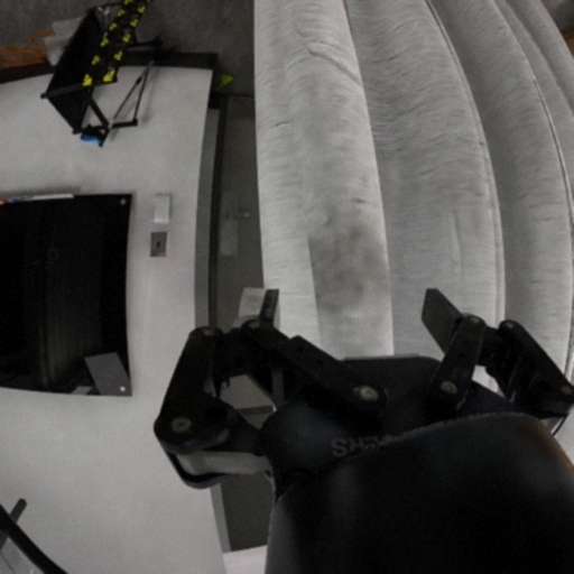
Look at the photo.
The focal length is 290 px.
Q1. Depth order question: does pixel (29, 433) come after pixel (186, 346) going away from the camera? True or false?
A1. True.

Q2. Depth reading at pixel (102, 290)? [cm] Digits only.
A2. 104.6

Q3. How far back from the lens is pixel (178, 90)? [cm] Digits only.
A3. 119.6

Q4. Can you see whether pixel (202, 466) or pixel (8, 204) is farther from the camera?
A4. pixel (8, 204)

Q5. What's the camera's distance to pixel (315, 543)? [cm] Digits only.
A5. 3.0

